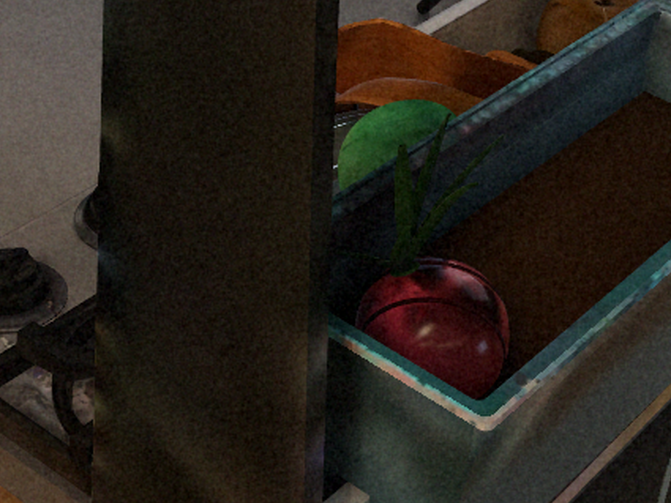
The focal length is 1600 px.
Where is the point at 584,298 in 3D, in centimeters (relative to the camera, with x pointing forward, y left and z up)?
(55.9, -8.7, -1.7)

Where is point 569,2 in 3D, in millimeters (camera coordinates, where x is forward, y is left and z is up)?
(1062, -156, 167)

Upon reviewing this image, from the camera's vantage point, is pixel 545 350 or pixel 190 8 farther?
pixel 545 350

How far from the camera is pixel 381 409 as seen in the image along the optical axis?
49.0cm

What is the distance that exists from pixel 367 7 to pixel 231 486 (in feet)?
5.607

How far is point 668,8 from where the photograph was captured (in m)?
0.656

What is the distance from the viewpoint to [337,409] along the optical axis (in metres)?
0.506

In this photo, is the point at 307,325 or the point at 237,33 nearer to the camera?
the point at 237,33

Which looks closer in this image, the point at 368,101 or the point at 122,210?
the point at 122,210

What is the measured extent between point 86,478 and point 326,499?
13.0 cm

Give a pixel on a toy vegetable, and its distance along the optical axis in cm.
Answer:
[457,314], 49.8 cm

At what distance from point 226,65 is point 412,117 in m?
0.301

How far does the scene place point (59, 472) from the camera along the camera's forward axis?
635 millimetres

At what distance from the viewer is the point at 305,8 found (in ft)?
1.251

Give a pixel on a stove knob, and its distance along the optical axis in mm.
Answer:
(22, 283), 706 mm

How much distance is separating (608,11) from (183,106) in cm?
68.0

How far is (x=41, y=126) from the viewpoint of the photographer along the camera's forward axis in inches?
73.71

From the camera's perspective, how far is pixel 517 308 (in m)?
0.551

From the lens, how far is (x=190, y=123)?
429mm
